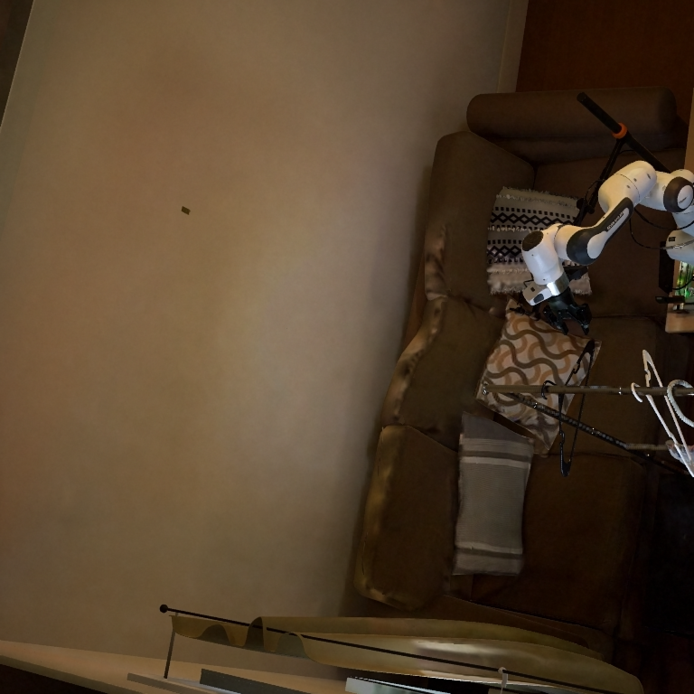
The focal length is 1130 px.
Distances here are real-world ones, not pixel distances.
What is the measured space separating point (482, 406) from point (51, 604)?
1.888 meters

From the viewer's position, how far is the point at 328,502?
462.4 cm

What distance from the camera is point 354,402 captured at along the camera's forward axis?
4767 mm

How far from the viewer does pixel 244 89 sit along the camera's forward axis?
4346mm

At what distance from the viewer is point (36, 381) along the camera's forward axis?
11.854ft

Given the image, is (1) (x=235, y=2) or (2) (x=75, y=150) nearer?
(2) (x=75, y=150)

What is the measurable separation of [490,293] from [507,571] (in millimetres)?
1102

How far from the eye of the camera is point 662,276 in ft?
13.352

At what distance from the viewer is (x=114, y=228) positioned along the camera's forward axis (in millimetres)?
3863

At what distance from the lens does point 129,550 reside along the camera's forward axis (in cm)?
386.5

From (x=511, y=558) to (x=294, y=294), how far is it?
1.340 metres

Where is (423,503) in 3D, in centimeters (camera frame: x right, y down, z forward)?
(29.8, 61.2, 442.2)

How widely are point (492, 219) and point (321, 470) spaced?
4.085 feet

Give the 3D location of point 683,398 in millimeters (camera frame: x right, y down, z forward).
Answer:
(1366, 211, 4594)

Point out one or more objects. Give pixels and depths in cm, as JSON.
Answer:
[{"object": "grey striped pillow", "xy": [500, 454], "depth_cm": 442.8}, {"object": "black coat hanger", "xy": [564, 465], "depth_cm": 326.1}, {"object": "metallic clothes rack", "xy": [607, 438], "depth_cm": 371.9}, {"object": "white coat hanger", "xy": [651, 399], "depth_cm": 304.1}]

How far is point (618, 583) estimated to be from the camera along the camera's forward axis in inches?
164.18

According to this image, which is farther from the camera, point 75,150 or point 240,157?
point 240,157
